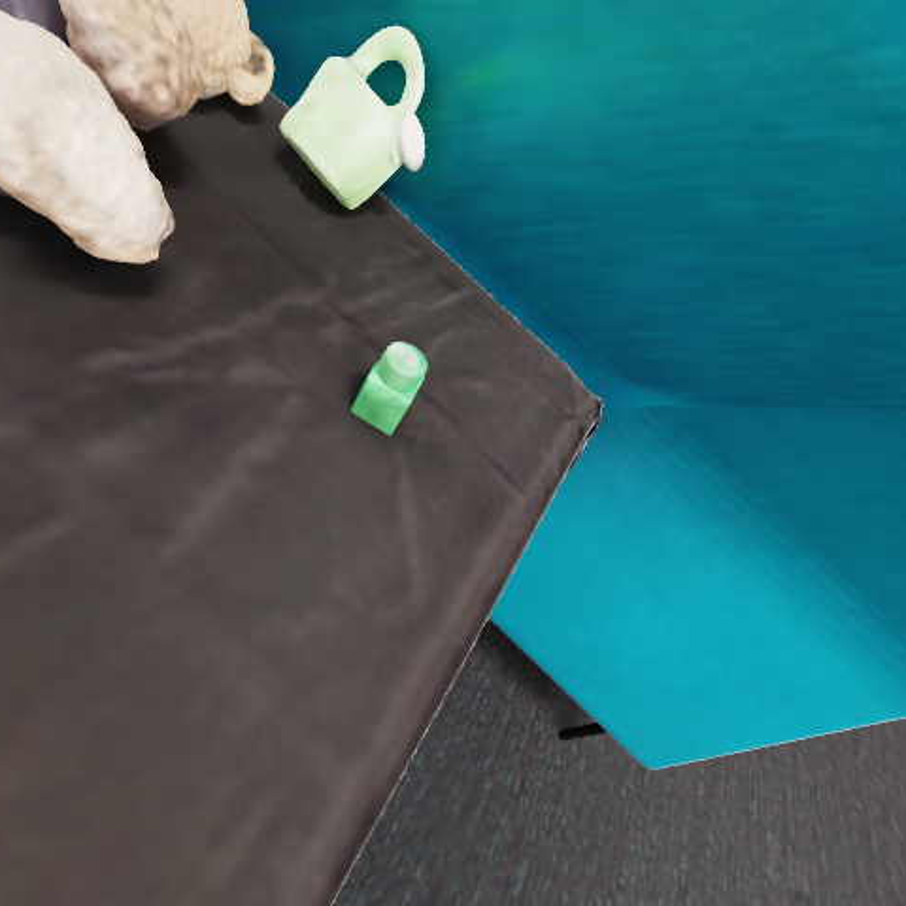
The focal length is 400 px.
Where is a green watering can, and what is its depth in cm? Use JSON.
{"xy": [329, 119], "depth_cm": 32.2}
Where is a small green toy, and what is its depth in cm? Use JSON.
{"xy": [382, 387], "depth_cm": 23.6}
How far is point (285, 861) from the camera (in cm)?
14.5
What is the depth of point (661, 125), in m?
0.272
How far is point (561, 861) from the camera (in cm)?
68.6
